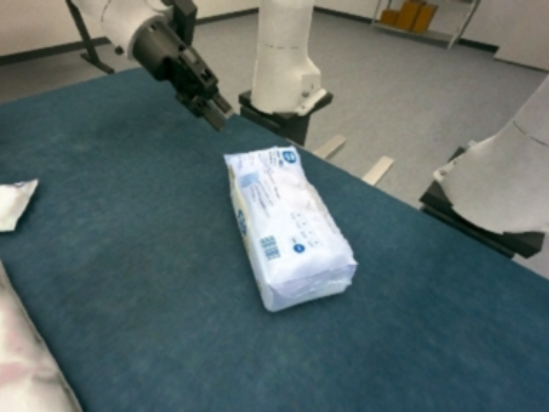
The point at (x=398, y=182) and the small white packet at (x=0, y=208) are 71 inches apart.
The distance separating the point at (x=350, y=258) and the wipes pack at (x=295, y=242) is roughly 3 inches.
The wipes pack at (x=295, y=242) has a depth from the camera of 11 inches.
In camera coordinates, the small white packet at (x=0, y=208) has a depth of 14 inches.
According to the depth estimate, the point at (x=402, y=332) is 12 inches from the camera.
